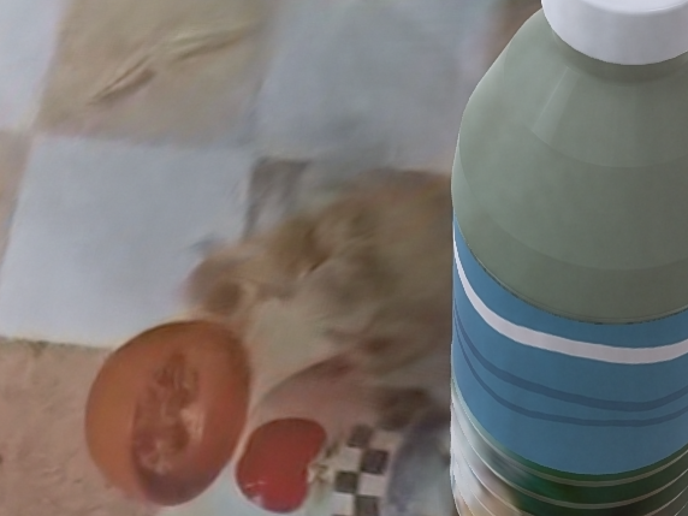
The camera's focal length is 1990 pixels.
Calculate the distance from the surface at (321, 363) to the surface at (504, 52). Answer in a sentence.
They're about 16.8 cm apart.
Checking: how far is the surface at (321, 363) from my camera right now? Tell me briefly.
Estimated at 51.5 cm.
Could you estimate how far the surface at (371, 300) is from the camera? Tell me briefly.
52.5 cm or so.
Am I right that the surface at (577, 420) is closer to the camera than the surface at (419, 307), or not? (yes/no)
Yes.
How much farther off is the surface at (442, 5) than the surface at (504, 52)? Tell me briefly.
Around 20.8 cm deeper.
